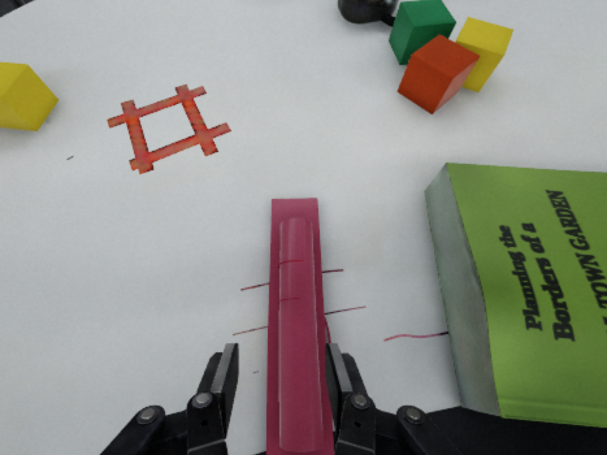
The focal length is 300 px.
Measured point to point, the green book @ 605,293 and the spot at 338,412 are 8 inches apart.
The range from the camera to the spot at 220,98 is 13 inches.
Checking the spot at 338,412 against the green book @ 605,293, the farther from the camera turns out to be the green book @ 605,293.
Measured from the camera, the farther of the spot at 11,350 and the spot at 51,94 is the spot at 51,94.
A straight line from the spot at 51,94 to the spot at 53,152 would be 3 inches long.
